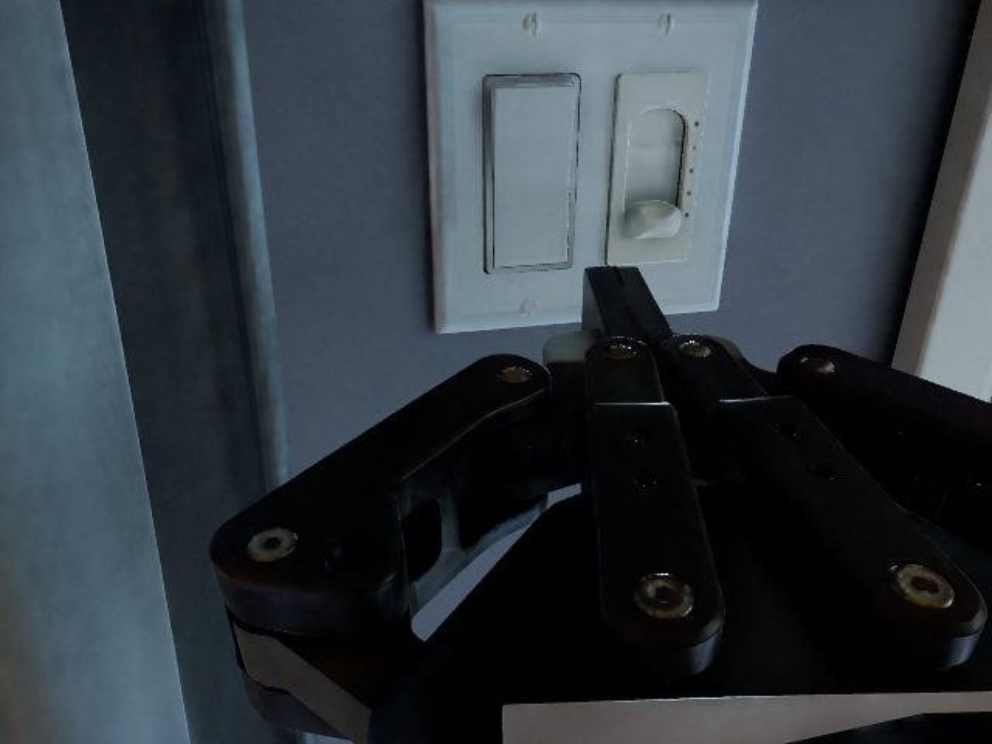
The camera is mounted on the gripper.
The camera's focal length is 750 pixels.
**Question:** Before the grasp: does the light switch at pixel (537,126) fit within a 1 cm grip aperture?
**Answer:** No.

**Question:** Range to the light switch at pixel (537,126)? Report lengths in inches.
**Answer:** 9.9 in.

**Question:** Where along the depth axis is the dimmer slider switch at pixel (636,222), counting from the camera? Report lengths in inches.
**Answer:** 10.7 in.

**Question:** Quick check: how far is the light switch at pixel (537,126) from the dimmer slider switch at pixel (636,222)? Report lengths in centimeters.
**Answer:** 5.0 cm.

